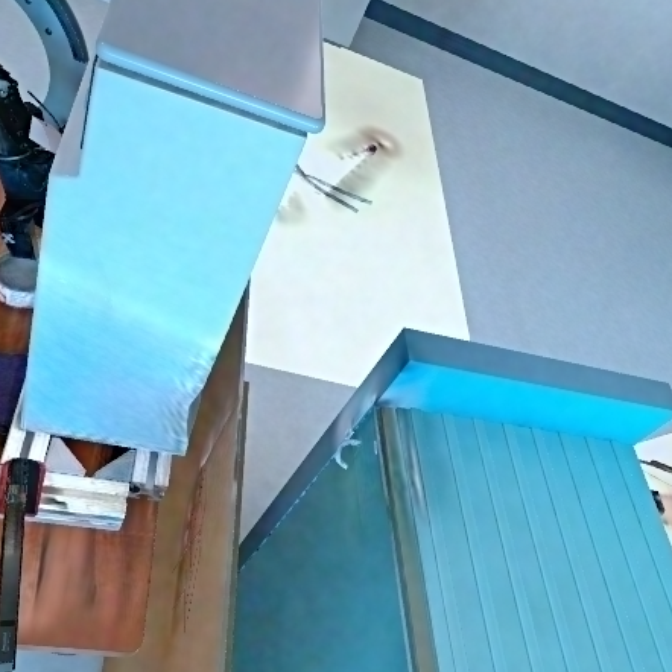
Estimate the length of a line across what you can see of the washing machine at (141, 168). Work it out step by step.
True size ≈ 15.5 cm
Endpoints: (61, 140), (275, 216)
Size in pixels = sqrt((275 - 61)^2 + (216 - 140)^2) = 227 px
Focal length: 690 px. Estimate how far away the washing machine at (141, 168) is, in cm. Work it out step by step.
Depth = focal length * true size / size in pixels = 690 * 15.5 / 227 = 47.1 cm
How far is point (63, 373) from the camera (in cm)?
63.0
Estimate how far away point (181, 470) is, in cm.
93.4
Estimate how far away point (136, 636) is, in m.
0.678
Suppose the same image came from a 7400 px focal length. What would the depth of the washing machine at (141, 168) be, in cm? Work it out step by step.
Depth = focal length * true size / size in pixels = 7400 * 15.5 / 227 = 505.3 cm
